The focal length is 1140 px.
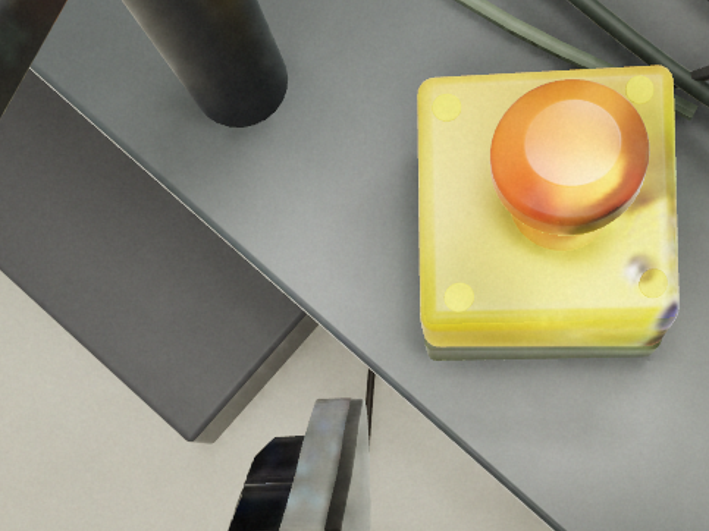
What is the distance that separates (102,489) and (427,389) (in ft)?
2.71

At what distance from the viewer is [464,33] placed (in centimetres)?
37.6

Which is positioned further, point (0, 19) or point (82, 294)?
point (82, 294)

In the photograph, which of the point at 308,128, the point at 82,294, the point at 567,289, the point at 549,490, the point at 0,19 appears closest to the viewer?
the point at 0,19

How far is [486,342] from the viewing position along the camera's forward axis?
1.068 feet

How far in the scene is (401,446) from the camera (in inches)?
43.26

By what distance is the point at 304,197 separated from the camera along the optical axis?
371 mm

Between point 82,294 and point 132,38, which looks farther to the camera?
point 82,294

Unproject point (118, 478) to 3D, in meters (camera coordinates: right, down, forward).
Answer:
(-0.228, 0.206, 1.119)

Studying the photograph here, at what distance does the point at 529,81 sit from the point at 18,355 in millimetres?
926

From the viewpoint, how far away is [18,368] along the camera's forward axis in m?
1.15

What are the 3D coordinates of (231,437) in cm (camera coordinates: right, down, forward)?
(-11.9, 16.7, 111.6)

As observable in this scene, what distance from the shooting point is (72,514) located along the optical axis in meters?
1.12

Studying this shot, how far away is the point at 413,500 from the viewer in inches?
42.87

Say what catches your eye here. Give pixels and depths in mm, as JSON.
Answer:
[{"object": "stop button", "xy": [514, 220], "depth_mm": 307}]

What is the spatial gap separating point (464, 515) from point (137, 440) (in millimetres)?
325

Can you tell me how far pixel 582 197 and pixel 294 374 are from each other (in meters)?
0.86

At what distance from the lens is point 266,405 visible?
111.8cm
